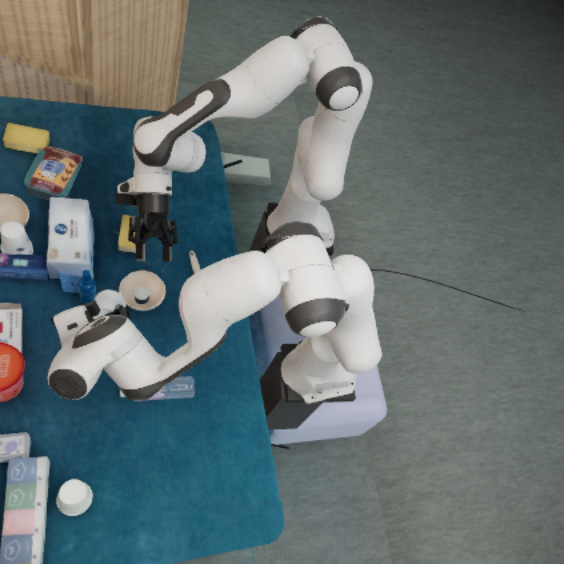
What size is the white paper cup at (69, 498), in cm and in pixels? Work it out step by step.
Real span ≈ 7.8 cm
Edge pixels: (57, 498), (92, 498)
Span in pixels = 92 − 57 = 35 px
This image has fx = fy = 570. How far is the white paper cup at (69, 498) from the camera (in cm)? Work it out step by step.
Depth = focal length × real span / span in pixels = 570 × 7.8 / 35 = 127.0 cm
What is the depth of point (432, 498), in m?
2.444
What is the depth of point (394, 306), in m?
2.827
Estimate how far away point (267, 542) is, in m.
1.416
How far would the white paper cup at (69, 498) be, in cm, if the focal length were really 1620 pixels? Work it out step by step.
Depth = focal length × real span / span in pixels = 1620 × 7.8 / 35 = 361.0 cm
